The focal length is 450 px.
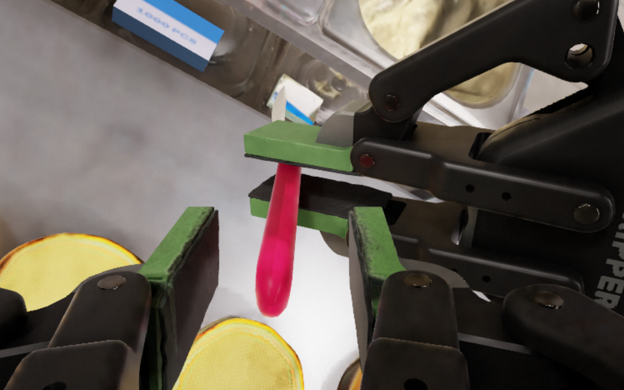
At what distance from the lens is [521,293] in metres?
0.07

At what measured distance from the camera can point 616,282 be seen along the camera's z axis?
11.8cm

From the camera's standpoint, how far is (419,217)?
0.15 meters

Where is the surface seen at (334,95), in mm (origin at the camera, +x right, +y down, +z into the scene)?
(24, -108, 488)

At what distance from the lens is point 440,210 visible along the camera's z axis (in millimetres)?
152

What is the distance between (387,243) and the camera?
0.10 metres

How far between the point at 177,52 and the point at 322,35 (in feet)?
0.60

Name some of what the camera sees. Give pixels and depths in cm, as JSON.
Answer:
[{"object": "red handled spoon", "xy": [284, 209], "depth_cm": 12.3}]

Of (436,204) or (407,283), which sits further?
(436,204)

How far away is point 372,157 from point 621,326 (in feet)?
0.26

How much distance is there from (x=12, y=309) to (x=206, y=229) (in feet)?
0.14

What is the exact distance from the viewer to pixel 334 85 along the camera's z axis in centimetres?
47.7

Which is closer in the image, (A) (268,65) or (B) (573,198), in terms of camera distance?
(B) (573,198)

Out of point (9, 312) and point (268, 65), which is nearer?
point (9, 312)

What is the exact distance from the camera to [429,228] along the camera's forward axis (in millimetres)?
141

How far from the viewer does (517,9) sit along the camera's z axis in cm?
10.0

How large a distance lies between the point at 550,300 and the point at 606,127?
0.06m

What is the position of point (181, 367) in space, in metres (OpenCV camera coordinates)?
(-0.026, 0.035, 0.092)
